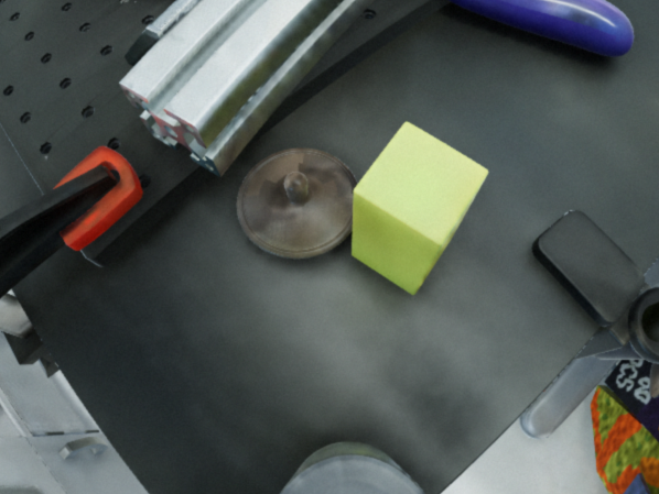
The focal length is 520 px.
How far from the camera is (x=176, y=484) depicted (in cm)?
18.0

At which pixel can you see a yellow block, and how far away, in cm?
(391, 206), 14.6 cm

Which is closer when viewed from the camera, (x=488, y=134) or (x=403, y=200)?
(x=403, y=200)

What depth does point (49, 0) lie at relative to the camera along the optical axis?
0.801 ft

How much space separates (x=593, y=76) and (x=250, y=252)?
0.617 feet

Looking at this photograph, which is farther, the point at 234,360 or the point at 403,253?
the point at 234,360

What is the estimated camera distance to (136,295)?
203mm

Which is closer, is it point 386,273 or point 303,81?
point 386,273

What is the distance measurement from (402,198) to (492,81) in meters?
0.120

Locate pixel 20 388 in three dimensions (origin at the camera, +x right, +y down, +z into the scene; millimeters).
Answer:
(-429, 189, 618)

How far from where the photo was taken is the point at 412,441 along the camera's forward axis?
0.600 feet

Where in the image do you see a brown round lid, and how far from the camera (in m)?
(311, 216), 0.199 m

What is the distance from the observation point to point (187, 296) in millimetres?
203

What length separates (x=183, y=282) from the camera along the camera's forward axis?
204 mm

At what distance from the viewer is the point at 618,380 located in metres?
0.776

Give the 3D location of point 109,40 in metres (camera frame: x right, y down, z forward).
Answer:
(-0.108, -0.104, 0.231)

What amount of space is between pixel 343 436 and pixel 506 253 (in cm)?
9.7

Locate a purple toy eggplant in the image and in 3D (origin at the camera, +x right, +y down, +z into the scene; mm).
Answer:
[566,3], at (111, -117, 213)

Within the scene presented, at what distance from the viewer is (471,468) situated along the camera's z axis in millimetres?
829

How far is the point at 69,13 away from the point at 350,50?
15.4cm
